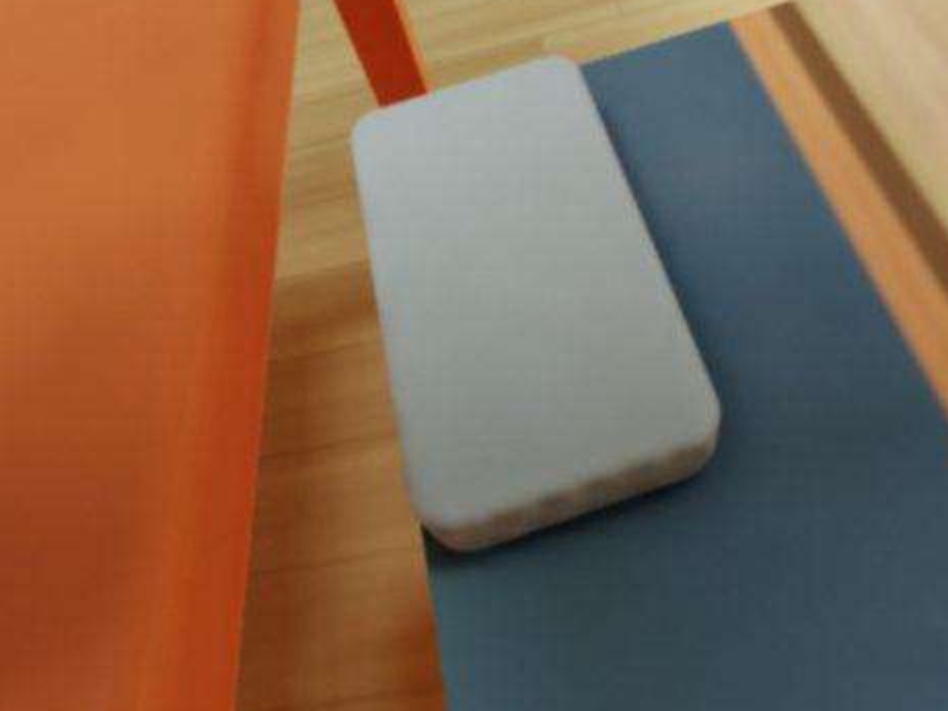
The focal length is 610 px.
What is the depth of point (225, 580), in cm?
12.3
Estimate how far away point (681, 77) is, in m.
0.18
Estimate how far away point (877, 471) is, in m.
0.12
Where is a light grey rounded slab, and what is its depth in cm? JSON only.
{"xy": [519, 422], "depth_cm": 11.5}
